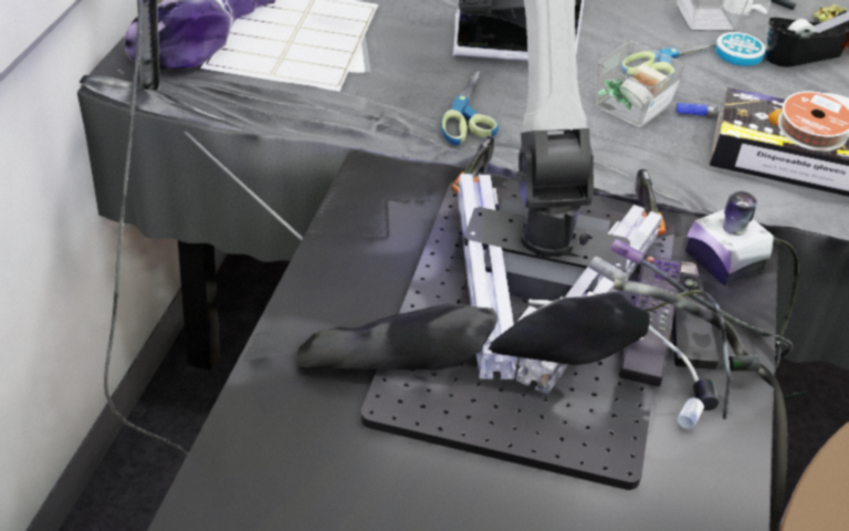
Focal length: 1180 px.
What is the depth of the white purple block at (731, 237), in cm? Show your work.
Physical size ≈ 9.3 cm
Edge pixels: (713, 214), (757, 271)
Apparent size = sqrt((757 - 713)^2 + (271 - 214)^2) = 72 px
Distance from the camera = focal length * physical size / apparent size = 1180 * 9.3 / 72 = 152.4 cm
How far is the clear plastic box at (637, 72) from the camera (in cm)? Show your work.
Physical size ≈ 12.1 cm
Edge pixels: (617, 118), (649, 47)
Apparent size = sqrt((649 - 617)^2 + (118 - 47)^2) = 78 px
Distance from the camera = focal length * physical size / apparent size = 1180 * 12.1 / 78 = 183.1 cm
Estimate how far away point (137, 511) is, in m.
2.038
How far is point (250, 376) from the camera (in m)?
1.313
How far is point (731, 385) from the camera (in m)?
1.360
